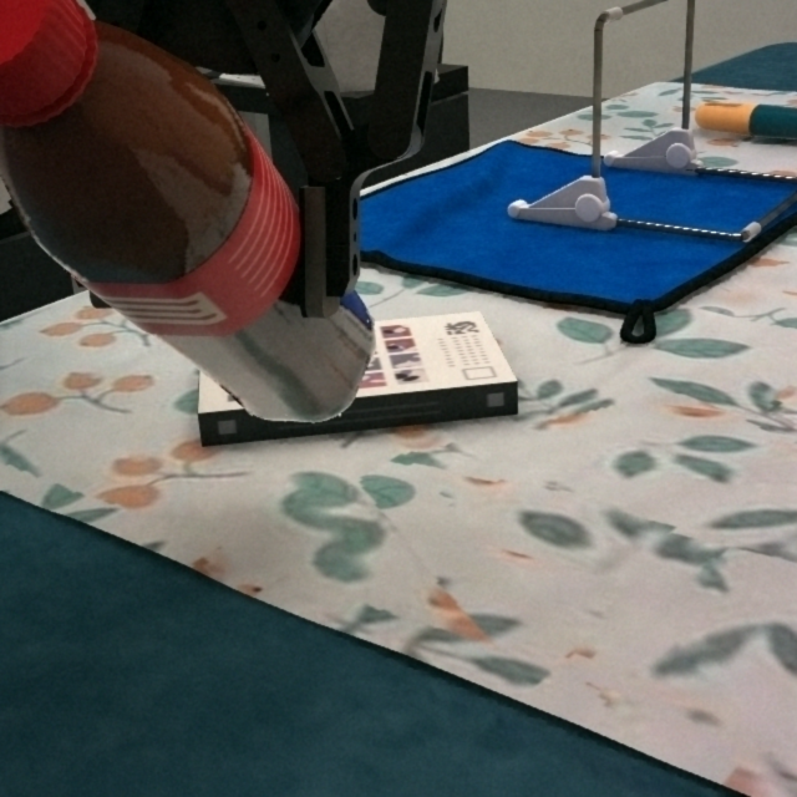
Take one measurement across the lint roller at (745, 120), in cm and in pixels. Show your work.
Real size ≈ 2.5 cm
Edges: (745, 135), (747, 103)
Apparent size = √((747 − 745)² + (135 − 103)²) = 32 px
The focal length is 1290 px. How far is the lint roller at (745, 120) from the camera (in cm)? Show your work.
Depth = focal length × real size ÷ apparent size = 1290 × 2.5 ÷ 32 = 100.8 cm
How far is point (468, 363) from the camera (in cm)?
60.2
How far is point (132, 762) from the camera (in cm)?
38.6
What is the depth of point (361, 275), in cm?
78.2
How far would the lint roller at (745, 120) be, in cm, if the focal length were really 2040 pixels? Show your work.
Depth = focal length × real size ÷ apparent size = 2040 × 2.5 ÷ 32 = 159.4 cm
